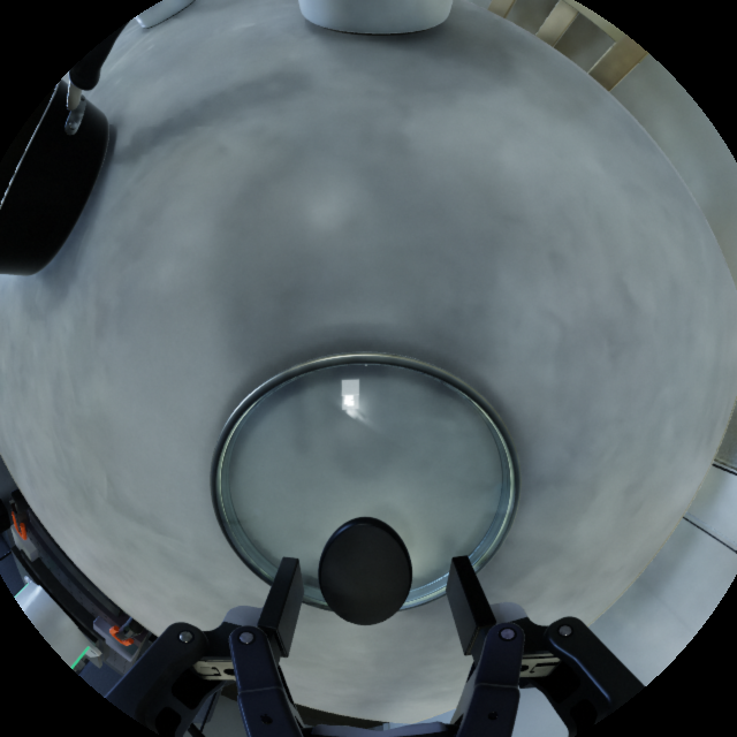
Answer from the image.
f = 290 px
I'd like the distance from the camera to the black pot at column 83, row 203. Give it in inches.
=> 4.5 inches.
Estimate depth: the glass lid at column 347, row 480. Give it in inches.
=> 4.5 inches.
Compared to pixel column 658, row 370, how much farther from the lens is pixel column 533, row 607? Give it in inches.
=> 0.9 inches.
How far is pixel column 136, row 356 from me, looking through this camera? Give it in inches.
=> 5.4 inches.
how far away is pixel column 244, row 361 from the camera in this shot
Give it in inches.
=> 5.4 inches.
